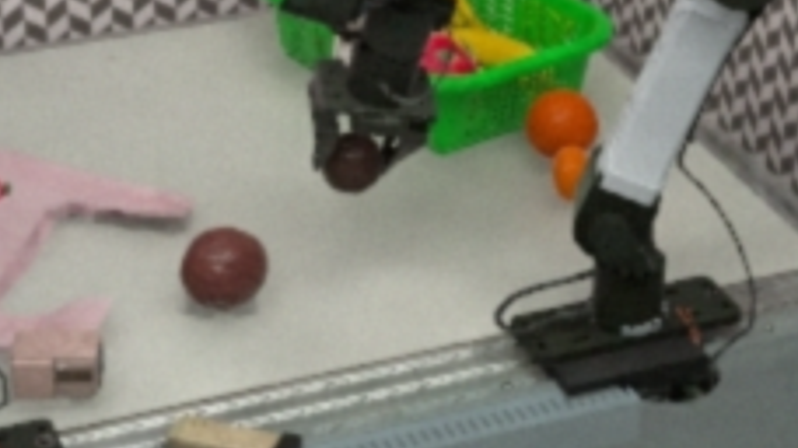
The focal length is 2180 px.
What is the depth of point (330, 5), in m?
1.77
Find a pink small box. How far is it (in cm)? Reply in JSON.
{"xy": [43, 365], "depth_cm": 180.3}
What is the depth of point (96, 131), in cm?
224.6
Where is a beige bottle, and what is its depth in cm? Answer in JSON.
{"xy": [218, 442], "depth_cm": 173.1}
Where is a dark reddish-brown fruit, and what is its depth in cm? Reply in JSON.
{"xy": [232, 274], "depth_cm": 190.8}
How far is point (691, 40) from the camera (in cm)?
175.9
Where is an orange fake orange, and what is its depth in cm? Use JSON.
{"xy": [544, 127], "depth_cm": 216.6}
